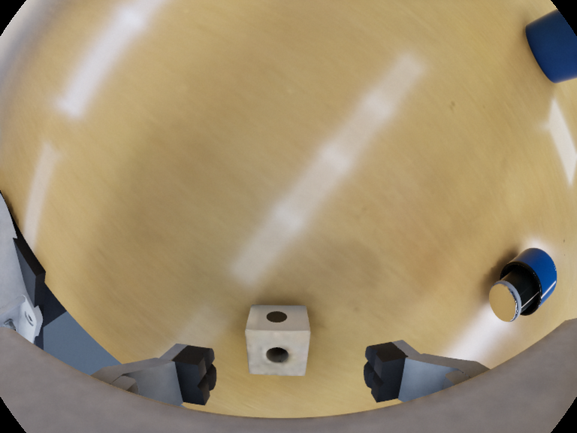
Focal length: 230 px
Measured from the camera, the white block seen at [270, 355] is 0.103 m away.
Along the camera's viewing axis, pixel [292, 309] is 0.117 m out.
Between pixel [318, 195] and the white block seen at [270, 355], the distance is 0.084 m.
The actual distance between pixel [337, 319] and pixel [325, 207] is close to 0.064 m.
The z-distance from the camera to pixel [347, 26] is 0.098 m.
From the viewpoint of this photo, pixel [107, 34] is 0.093 m away.
